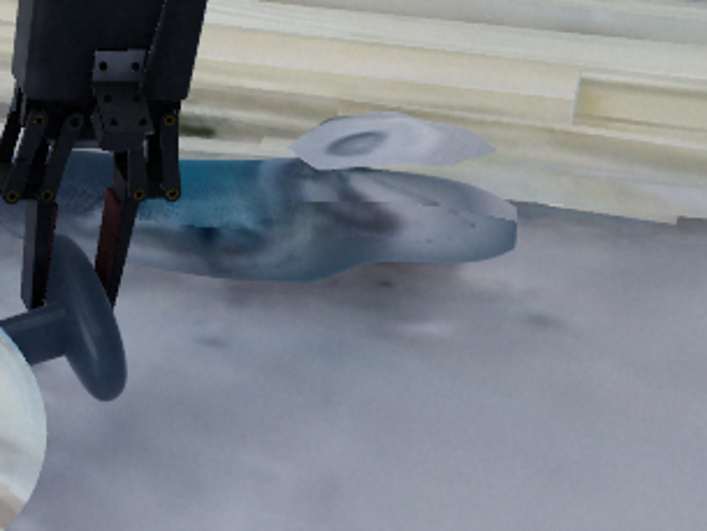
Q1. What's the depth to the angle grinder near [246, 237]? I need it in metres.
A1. 1.24m.

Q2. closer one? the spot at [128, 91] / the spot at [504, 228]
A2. The spot at [128, 91].

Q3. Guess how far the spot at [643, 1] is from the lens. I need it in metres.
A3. 1.38m.

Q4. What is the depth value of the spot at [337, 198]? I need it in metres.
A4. 1.23m.

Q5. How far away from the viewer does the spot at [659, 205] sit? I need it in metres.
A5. 1.31m.

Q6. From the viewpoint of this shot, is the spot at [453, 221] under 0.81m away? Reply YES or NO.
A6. NO.

